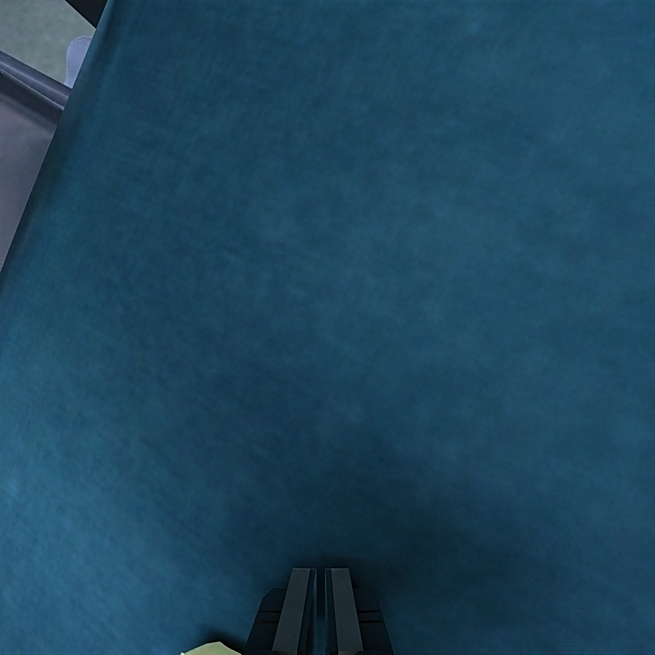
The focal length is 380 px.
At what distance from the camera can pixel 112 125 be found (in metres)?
0.15

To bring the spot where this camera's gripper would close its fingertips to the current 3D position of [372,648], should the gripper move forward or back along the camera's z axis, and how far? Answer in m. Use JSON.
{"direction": "back", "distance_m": 0.021}

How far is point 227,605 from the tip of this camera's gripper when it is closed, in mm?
42

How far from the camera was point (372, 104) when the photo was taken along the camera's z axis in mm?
119

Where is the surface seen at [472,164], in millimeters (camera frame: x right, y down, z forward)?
(42, -47, 110)

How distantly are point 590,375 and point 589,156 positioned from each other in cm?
5.9

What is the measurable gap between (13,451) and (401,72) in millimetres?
203

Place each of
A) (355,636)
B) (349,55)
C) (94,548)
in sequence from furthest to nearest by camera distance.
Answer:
(94,548) > (349,55) > (355,636)

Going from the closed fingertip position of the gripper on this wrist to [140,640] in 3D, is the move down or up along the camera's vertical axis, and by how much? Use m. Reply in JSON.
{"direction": "down", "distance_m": 0.033}

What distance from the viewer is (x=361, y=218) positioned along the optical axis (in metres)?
0.12

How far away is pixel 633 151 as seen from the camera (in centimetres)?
9.9

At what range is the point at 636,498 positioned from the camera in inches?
3.77

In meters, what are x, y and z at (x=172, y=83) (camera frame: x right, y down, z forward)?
(-0.058, -0.090, 0.140)

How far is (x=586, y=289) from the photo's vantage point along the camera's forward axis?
3.96 inches

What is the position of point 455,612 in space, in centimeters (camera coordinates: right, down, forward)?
(3.6, 8.0, 10.6)

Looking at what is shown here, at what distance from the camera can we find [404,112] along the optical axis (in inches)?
4.55

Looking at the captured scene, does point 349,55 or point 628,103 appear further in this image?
point 349,55

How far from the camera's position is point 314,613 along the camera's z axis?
10.1 cm

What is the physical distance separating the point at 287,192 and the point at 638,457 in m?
0.12

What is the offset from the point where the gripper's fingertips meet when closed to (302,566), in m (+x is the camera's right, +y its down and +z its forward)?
(-0.006, -0.003, 0.017)

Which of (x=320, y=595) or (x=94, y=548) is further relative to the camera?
(x=94, y=548)

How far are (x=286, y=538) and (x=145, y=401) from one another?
6.9cm

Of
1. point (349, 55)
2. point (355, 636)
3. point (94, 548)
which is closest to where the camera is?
point (355, 636)

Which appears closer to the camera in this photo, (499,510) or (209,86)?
(499,510)

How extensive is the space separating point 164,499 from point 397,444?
0.09 metres

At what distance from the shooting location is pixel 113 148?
146mm

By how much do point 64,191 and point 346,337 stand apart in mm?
131
